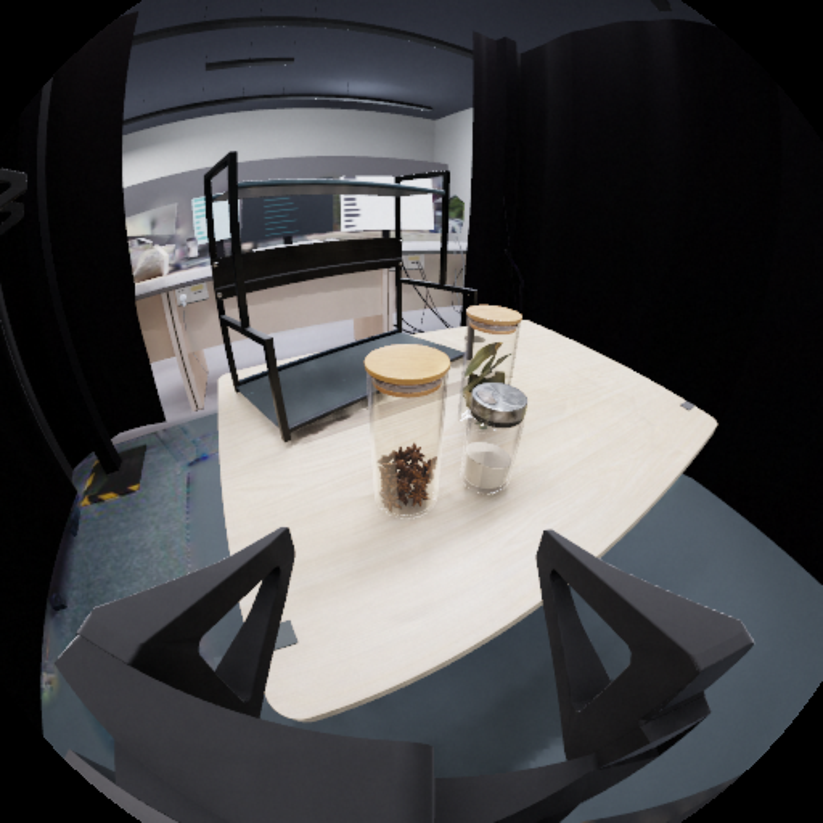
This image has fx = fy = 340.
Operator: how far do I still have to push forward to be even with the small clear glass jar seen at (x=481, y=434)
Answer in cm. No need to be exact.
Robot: 20 cm
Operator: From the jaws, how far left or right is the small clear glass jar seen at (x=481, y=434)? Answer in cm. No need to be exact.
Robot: 6 cm to the right
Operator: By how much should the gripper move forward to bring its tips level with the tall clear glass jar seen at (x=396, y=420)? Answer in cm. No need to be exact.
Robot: 15 cm
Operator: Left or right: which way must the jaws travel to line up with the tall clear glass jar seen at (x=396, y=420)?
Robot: left
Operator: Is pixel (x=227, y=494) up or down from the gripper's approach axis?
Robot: down
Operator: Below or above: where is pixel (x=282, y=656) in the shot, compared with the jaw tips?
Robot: below
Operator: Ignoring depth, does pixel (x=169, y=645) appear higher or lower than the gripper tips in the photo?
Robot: lower
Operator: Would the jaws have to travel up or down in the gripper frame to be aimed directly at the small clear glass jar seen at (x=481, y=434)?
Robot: down
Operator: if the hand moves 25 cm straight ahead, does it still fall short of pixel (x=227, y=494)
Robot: no
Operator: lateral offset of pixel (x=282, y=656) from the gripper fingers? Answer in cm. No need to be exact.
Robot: 10 cm to the left
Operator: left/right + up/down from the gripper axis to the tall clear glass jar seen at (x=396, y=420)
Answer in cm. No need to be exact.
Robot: 2 cm to the left, 2 cm down
